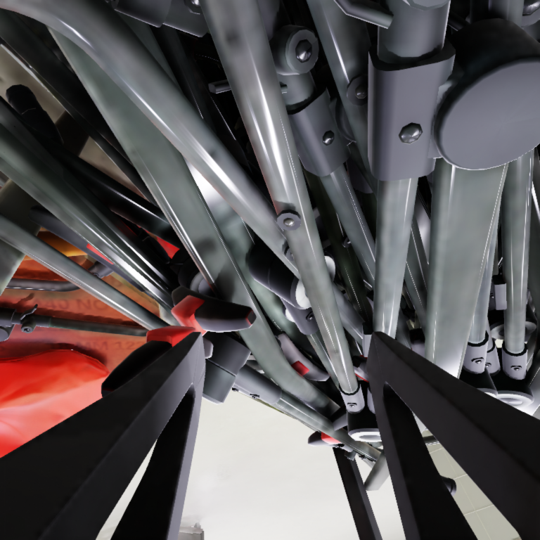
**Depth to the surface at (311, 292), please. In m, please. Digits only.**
0.223

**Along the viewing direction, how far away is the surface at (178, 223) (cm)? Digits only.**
22.0

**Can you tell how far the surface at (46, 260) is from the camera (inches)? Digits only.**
11.1

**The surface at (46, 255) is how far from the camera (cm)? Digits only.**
28.2

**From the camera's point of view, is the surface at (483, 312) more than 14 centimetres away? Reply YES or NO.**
YES

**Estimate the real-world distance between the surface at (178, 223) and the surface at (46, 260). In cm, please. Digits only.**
14.5

